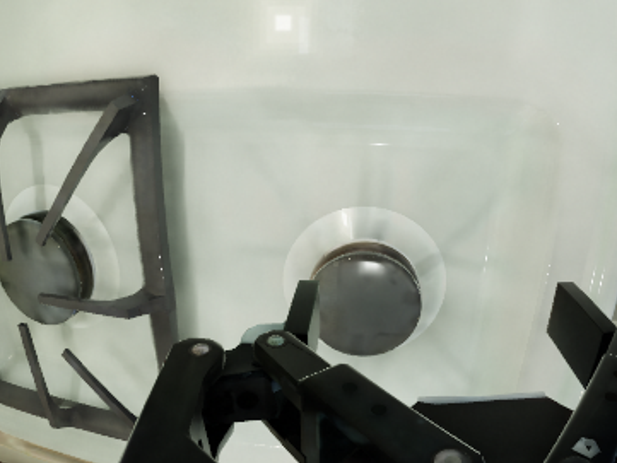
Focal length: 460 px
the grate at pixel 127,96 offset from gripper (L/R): left: 14.9 cm
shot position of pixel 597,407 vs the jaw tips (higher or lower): lower
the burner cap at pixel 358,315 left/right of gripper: left
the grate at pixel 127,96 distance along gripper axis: 6.4 cm
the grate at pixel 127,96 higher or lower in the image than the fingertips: higher
